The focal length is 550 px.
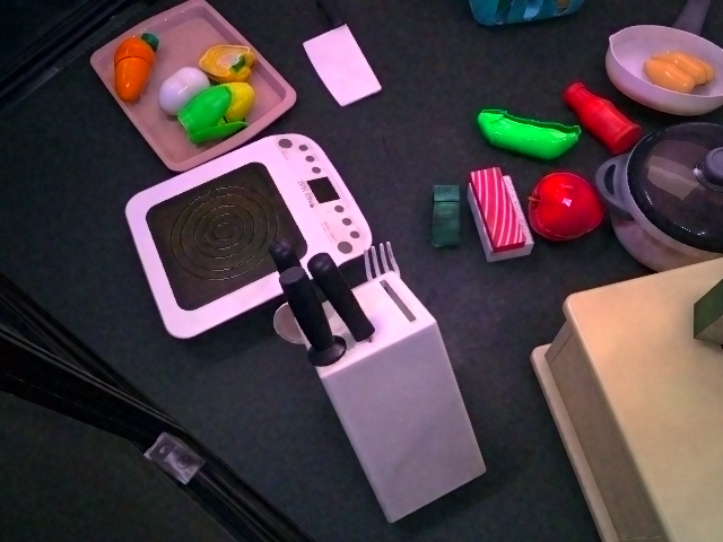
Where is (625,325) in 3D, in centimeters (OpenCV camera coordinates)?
(15.1, 3.1, 31.5)

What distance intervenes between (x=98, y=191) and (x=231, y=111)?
15.2 cm

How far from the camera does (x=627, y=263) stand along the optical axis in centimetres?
45.2

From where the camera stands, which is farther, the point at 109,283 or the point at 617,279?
the point at 109,283

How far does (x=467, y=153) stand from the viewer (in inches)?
20.39

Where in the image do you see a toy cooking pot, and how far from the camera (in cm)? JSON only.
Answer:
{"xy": [633, 227], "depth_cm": 42.5}

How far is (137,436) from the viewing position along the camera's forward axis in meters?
0.348

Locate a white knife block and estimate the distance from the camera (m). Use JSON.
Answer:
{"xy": [400, 419], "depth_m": 0.322}

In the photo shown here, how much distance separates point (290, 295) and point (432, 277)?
8.29 inches

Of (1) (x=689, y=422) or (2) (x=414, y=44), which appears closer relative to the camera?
(1) (x=689, y=422)

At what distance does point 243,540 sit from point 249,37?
1.670ft

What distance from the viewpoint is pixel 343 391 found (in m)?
0.300

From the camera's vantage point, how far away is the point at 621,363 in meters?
0.306

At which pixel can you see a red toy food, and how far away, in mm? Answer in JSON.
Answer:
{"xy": [567, 217], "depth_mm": 426}

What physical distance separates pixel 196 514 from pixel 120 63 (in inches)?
17.85

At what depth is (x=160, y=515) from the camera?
0.902ft

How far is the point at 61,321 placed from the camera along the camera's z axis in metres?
0.474

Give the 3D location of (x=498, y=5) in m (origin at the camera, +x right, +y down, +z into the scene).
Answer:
(0.142, -0.276, 0.569)

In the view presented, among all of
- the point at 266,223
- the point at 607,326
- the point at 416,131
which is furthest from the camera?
the point at 416,131

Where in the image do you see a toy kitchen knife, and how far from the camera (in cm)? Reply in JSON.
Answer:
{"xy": [340, 288], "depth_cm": 28.4}

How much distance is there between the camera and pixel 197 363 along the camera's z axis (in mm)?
447

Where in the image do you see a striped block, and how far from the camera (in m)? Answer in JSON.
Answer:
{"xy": [507, 229], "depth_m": 0.439}
